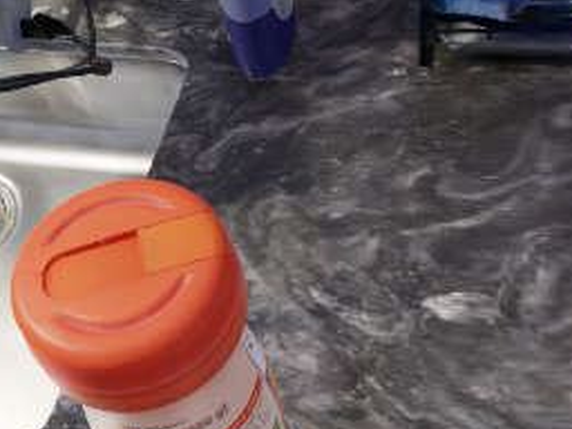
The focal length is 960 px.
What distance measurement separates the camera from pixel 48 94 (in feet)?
3.162

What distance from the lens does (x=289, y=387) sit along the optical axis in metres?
0.654

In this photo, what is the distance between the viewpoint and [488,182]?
0.734 metres

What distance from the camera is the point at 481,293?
0.677 m

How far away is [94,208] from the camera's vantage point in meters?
0.313

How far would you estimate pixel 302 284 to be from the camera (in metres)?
0.702

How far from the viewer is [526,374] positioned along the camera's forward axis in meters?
0.636

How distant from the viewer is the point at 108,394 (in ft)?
0.954

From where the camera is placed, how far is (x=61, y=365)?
285 mm
